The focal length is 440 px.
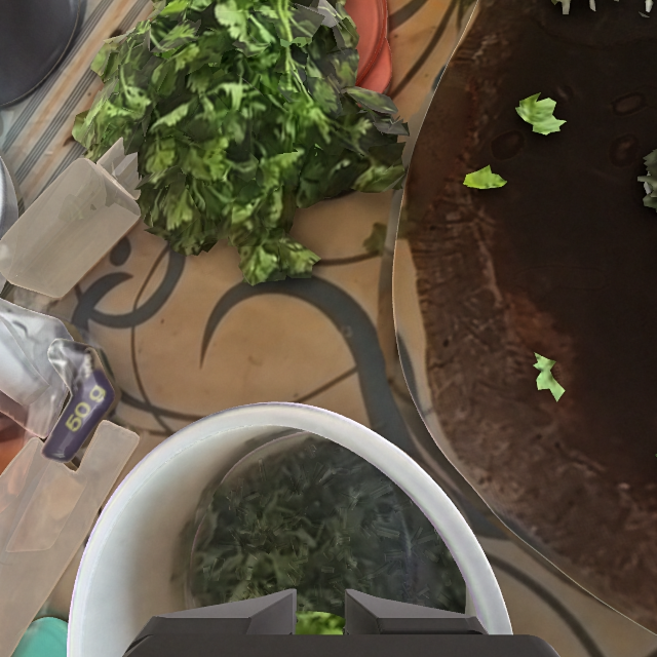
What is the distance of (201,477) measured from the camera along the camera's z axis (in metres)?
0.202

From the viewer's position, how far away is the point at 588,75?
20.9 centimetres

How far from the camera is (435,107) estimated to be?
0.229 metres

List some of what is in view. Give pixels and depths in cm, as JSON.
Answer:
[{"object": "translucent plastic container", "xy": [52, 233], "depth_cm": 27.1}, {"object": "leaf", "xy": [532, 108], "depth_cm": 21.3}, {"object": "purple packet", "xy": [91, 406], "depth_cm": 24.8}]

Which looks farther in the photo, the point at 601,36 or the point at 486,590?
the point at 601,36

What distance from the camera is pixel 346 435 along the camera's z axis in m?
0.145

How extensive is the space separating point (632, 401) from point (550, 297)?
5.3cm

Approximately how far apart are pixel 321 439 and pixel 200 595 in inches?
3.70

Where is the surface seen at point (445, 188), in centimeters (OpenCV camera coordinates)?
(5.8, -7.0, 21.9)

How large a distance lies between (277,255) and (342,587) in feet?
0.575

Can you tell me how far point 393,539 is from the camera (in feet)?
0.663

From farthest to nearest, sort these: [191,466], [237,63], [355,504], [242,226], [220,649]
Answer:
1. [242,226]
2. [237,63]
3. [355,504]
4. [191,466]
5. [220,649]

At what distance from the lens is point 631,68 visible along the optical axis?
20.4 cm

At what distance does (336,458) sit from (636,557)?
124 mm

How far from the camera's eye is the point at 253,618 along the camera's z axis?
78 mm

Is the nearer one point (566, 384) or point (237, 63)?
point (566, 384)

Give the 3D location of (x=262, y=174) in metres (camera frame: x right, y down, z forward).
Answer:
(-0.037, -0.086, 0.245)

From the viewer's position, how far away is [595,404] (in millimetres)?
183
